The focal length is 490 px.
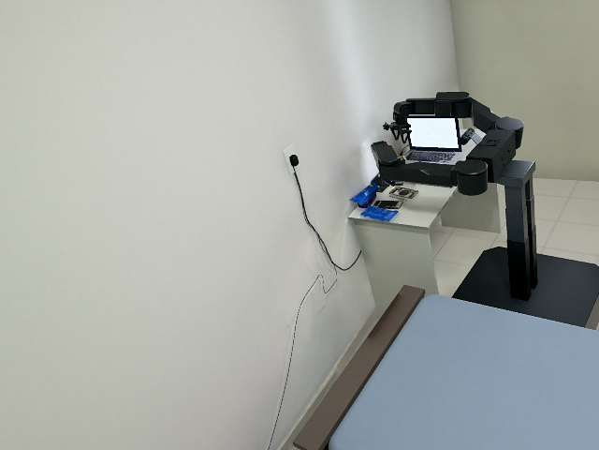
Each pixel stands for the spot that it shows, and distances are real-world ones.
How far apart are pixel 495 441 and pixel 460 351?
40.0 cm

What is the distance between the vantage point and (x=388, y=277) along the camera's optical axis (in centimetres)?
266.8

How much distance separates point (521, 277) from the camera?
2.324 meters

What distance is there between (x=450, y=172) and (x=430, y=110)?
65.8 cm

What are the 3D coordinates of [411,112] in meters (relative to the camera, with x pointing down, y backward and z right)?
(-0.596, -2.612, 0.591)

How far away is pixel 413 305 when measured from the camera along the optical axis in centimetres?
228.0

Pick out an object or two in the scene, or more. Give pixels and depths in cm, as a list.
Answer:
- blue screen package (370, 212): 248.4 cm

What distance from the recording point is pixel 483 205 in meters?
3.225

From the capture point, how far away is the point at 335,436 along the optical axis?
1.802 meters

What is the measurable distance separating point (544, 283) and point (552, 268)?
12.4 centimetres

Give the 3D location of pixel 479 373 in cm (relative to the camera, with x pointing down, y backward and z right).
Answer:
(55.6, -185.4, 67.6)

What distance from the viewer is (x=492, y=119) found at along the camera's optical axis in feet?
7.578

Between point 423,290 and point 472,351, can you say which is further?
point 423,290

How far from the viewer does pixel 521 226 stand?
7.116 feet

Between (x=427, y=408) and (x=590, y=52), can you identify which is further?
(x=590, y=52)

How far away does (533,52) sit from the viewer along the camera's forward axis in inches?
126.80

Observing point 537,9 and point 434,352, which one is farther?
point 537,9

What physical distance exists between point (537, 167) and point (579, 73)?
0.738 m
